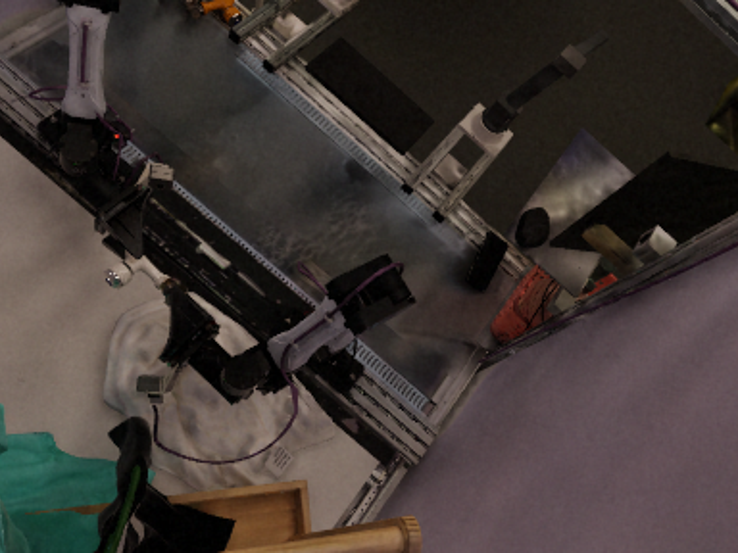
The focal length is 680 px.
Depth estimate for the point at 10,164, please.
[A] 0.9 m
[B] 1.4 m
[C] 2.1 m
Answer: B
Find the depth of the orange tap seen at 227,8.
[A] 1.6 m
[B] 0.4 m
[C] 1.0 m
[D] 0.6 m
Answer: A
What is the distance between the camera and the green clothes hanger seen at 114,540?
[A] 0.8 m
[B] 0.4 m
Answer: A
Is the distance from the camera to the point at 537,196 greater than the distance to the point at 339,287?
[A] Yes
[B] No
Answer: A
